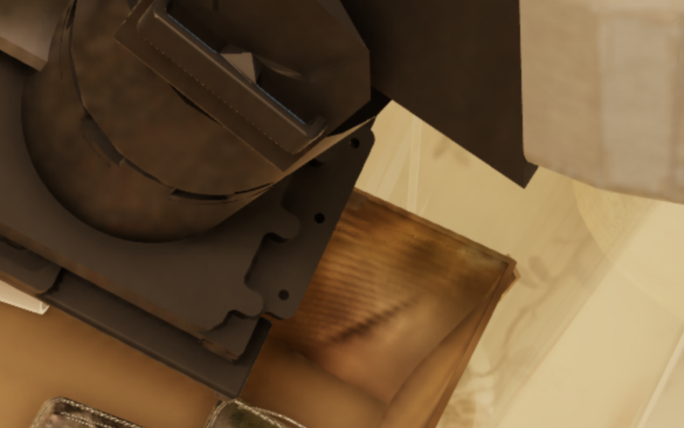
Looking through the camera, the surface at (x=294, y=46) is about 30.8 cm away.
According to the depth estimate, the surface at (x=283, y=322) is 60.5 cm from the camera.
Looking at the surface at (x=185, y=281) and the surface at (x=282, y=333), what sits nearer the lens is the surface at (x=185, y=281).
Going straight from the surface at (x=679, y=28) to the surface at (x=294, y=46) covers 6.1 cm.
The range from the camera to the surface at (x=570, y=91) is 29.3 cm.
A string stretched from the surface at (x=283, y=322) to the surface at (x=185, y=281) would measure 14.9 cm.
